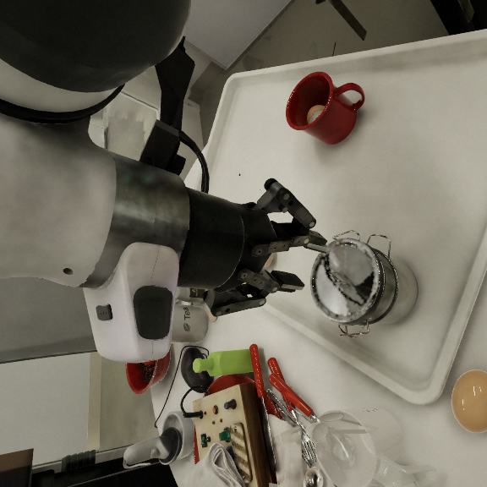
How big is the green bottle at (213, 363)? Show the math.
Real size ≈ 10.4 cm
Endpoints: (192, 366), (251, 359)
Size in pixels = √((251 − 192)² + (366 − 359)²) = 59 px
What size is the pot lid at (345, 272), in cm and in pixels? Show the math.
Real size ≈ 10.0 cm
Endpoints: (345, 237), (345, 322)
Size in pixels = 322 − 237 = 85 px
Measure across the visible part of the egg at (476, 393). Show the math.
Real size ≈ 6.1 cm
Endpoints: (476, 369), (476, 432)
Size in pixels = 432 − 369 = 63 px
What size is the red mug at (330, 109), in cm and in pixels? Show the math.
Real size ≈ 11.4 cm
Endpoints: (290, 94), (356, 120)
Size in pixels = √((356 − 290)² + (120 − 94)²) = 71 px
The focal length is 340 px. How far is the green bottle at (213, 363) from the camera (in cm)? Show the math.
Distance from the camera = focal length × real size / size in pixels = 340 × 10.4 / 59 = 59.9 cm
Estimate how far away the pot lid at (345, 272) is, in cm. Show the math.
Distance from the camera = focal length × real size / size in pixels = 340 × 10.0 / 85 = 40.0 cm
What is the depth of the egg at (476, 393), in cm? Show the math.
Distance from the camera = focal length × real size / size in pixels = 340 × 6.1 / 63 = 32.9 cm
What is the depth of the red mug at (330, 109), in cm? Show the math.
Distance from the camera = focal length × real size / size in pixels = 340 × 11.4 / 71 = 54.6 cm
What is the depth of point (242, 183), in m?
0.743
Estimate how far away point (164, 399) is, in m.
0.820
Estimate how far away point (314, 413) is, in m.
0.516
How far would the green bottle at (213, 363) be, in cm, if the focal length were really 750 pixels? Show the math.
Distance from the camera = focal length × real size / size in pixels = 750 × 10.4 / 59 = 132.2 cm
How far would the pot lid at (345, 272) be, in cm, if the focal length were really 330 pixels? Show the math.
Distance from the camera = focal length × real size / size in pixels = 330 × 10.0 / 85 = 38.8 cm
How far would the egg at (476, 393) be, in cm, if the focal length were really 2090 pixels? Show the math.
Distance from the camera = focal length × real size / size in pixels = 2090 × 6.1 / 63 = 202.4 cm
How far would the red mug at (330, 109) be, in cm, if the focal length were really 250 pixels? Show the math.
Distance from the camera = focal length × real size / size in pixels = 250 × 11.4 / 71 = 40.1 cm
